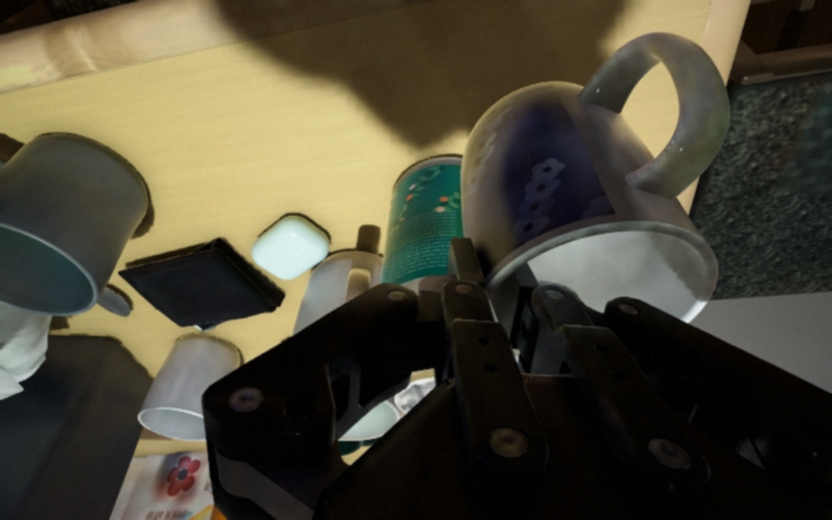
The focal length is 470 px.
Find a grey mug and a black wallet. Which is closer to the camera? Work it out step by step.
Grey mug: pixel (76, 223), depth ≈ 27.2 cm
Black wallet: pixel (195, 287), depth ≈ 39.4 cm
Depths: 27.2 < 39.4
Closer: grey mug
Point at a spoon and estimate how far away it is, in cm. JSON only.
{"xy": [106, 299], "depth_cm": 43.8}
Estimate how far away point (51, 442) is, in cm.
41.0
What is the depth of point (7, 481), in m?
0.386
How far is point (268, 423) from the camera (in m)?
0.077
